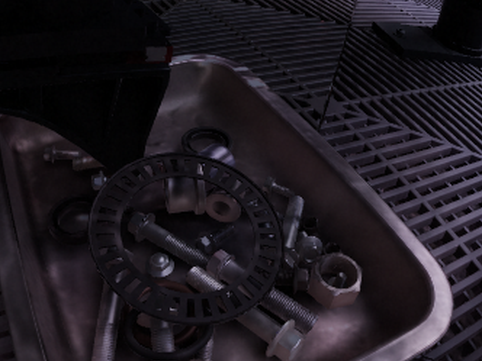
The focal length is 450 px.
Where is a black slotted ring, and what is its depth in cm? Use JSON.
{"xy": [161, 158], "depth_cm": 22.8}
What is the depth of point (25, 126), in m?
0.289
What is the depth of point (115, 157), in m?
0.239
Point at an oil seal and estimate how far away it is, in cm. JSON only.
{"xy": [55, 229], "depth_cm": 23.7}
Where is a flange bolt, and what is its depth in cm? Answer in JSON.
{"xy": [177, 245], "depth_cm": 22.5}
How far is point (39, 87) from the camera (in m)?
0.180
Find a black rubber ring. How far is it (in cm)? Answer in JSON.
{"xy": [170, 355], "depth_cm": 17.9}
